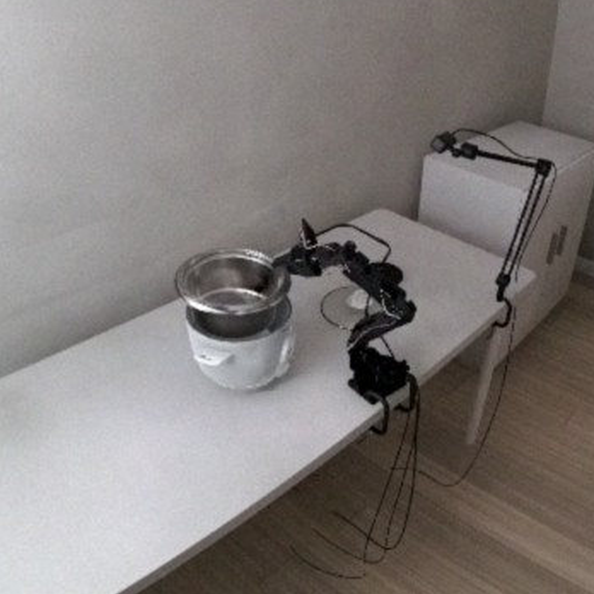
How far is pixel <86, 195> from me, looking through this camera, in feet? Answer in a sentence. From the viewpoint of this photo, pixel <86, 195> is 3.9 ft away.
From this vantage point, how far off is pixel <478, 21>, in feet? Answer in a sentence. The camera is separated from pixel <478, 21> by 6.3 ft.
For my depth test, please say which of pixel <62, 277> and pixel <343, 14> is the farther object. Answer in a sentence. Measured from the camera, the farther of pixel <62, 277> and pixel <343, 14> is pixel <343, 14>.
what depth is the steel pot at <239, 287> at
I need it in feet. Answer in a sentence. The depth of the steel pot at <239, 287> is 4.0 ft.
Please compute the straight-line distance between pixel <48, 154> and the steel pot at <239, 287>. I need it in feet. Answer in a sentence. Pixel <48, 154> and the steel pot at <239, 287> are 1.6 ft apart.
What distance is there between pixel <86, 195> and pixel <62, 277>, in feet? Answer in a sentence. Measured point to point, pixel <86, 195> and pixel <62, 277> are 0.7 ft apart.
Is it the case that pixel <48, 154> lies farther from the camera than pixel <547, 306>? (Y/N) N
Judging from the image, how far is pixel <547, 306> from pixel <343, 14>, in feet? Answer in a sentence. The actual distance between pixel <547, 306> and pixel <343, 14> is close to 5.5 ft.
